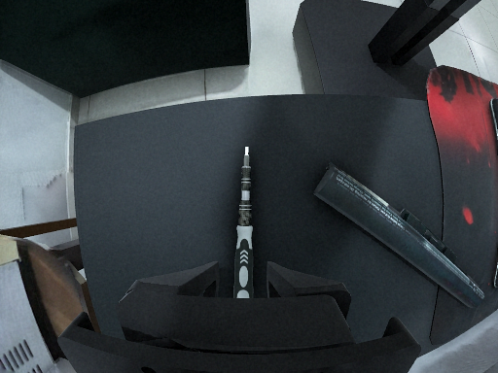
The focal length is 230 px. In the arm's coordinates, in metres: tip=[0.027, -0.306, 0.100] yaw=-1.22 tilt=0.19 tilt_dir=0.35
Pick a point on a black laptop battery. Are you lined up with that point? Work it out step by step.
Black laptop battery: pixel (360, 202)
Where the gripper would land: (243, 259)
Offset right in the picture ≈ 0.087 m
Offset up in the picture ≈ 0.043 m
Picture right, in the arm's axes = (cos(yaw), sin(yaw)) = (cos(-1.22), sin(-1.22)) = (0.344, -0.939)
Picture up, in the arm's axes = (-sin(yaw), cos(yaw)) = (0.939, 0.344)
Move = offset right × picture right + offset up × picture up = 0.087 × (0.344, -0.939) + 0.043 × (0.939, 0.344) = (0.070, -0.067) m
New position = tip + move = (0.027, -0.306) + (0.070, -0.067) = (0.097, -0.373) m
Length of the move = √(0.070² + (-0.067)²) = 0.097 m
Lined up (within 0.02 m)? 0.097 ≥ 0.02, so no
